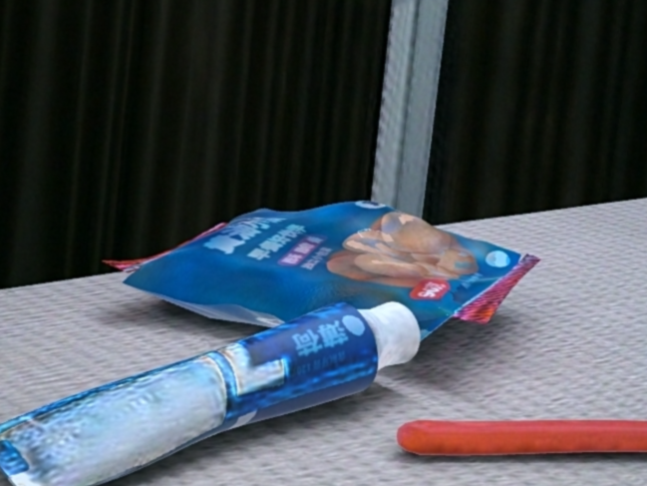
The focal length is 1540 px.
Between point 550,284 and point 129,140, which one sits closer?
point 550,284

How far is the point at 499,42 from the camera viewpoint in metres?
1.41

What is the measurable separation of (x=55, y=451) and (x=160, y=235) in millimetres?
752

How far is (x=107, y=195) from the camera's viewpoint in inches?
48.66

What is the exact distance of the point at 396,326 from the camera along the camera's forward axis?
643 mm

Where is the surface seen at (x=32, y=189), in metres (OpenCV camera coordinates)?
(-0.222, -0.041, 1.175)

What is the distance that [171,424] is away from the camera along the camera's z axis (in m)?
0.57

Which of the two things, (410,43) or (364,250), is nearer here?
(364,250)

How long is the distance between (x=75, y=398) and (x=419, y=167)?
920mm

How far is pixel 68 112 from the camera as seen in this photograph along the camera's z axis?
117.2 cm

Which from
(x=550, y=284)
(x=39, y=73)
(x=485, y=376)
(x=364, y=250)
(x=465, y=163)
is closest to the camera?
(x=485, y=376)

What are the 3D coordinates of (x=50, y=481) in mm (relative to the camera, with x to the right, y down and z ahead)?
(-96, 83, 539)

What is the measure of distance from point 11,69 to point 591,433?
0.65 meters

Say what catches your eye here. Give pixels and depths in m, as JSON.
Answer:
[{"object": "blue snack bag", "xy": [210, 271], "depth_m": 0.713}, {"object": "red curved stick", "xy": [645, 440], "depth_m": 0.601}]

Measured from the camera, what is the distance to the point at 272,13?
51.15 inches

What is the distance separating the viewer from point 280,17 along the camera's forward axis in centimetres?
131.0

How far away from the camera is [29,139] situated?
1.16 metres

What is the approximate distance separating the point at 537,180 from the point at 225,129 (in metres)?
0.32
